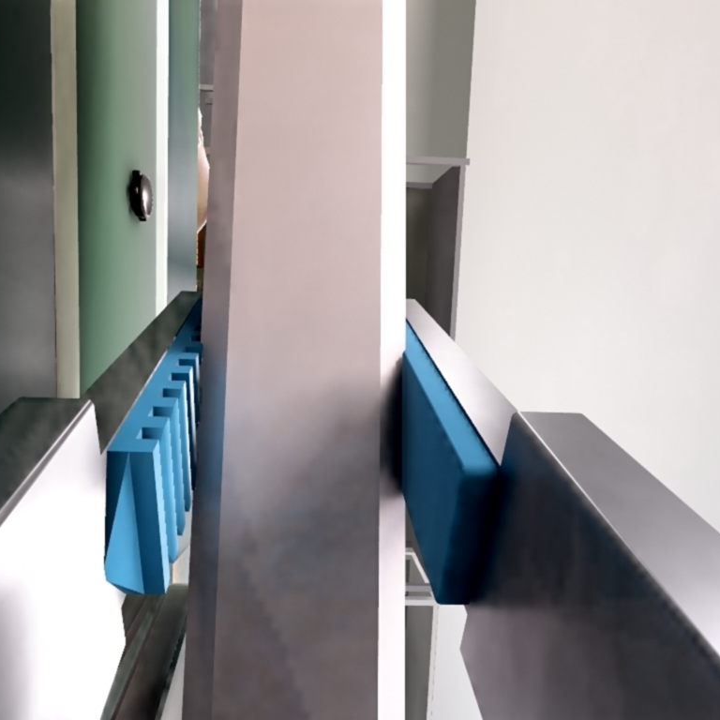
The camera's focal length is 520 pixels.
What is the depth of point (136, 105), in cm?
55.7
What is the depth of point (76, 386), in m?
0.404
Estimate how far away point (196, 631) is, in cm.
6.1
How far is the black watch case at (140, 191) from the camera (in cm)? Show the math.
True size ~ 5.3 cm
Edge pixels: (140, 170), (140, 221)
Size in the image = 221 - 170 = 51 px
Depth = focal length * true size / size in the image = 520 * 5.3 / 51 = 54.0 cm
